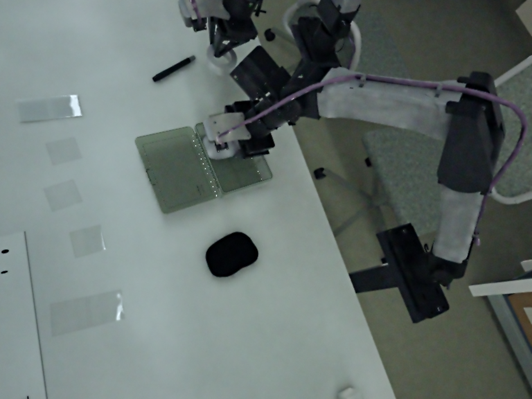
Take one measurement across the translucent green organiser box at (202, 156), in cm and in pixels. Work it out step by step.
True size ≈ 16.1 cm
Edges: (194, 126), (215, 199)
Apparent size = √((215 - 194)² + (199 - 126)²) = 76 px
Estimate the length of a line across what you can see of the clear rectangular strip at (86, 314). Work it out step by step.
True size ≈ 5.1 cm
Edges: (83, 297), (89, 327)
Apparent size = √((89 - 83)² + (327 - 297)²) = 31 px
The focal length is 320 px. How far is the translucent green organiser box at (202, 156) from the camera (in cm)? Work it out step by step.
Depth = focal length · true size / apparent size = 320 · 16.1 / 76 = 67.8 cm
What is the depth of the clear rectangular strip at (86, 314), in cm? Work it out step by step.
Depth = focal length · true size / apparent size = 320 · 5.1 / 31 = 52.6 cm
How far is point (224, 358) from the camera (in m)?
0.581
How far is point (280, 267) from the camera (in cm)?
67.0
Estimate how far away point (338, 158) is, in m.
1.769
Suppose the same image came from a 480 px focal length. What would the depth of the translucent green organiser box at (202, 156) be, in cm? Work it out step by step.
Depth = focal length · true size / apparent size = 480 · 16.1 / 76 = 101.7 cm
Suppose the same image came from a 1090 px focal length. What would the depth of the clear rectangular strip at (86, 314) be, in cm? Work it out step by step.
Depth = focal length · true size / apparent size = 1090 · 5.1 / 31 = 179.3 cm
